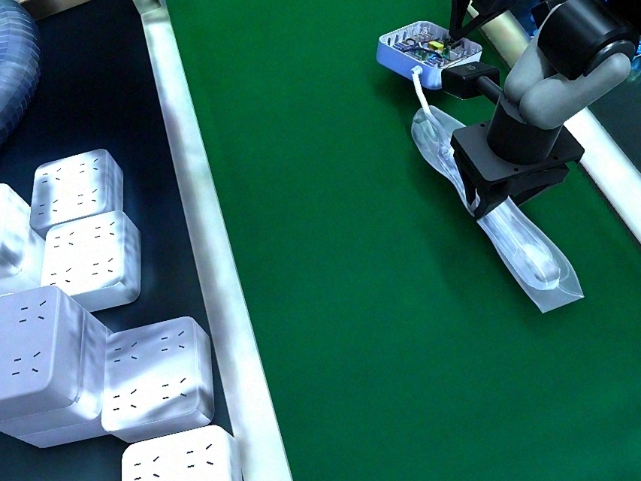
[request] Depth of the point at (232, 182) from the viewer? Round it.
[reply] 30 inches.
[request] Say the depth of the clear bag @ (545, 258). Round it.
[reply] 22 inches.
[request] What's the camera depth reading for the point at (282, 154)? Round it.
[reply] 30 inches.
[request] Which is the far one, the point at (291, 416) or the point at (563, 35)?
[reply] The point at (291, 416).
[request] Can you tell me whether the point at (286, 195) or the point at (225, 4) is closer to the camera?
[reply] The point at (286, 195).
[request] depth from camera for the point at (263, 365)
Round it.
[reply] 24 inches.
